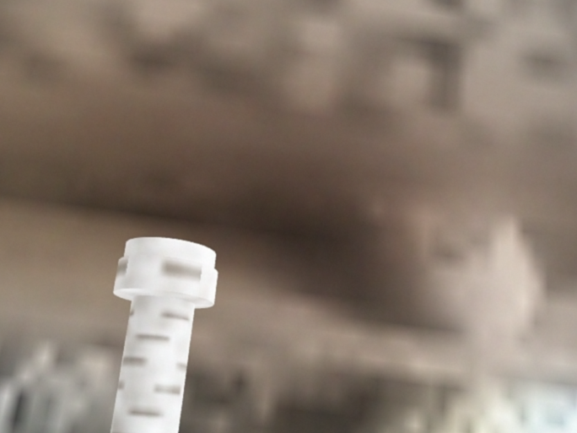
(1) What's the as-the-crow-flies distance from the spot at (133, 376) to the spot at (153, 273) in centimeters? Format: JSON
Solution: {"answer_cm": 2}
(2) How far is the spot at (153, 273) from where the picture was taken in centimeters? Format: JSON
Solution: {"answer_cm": 12}
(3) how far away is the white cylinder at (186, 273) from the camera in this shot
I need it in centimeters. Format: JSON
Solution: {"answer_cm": 12}
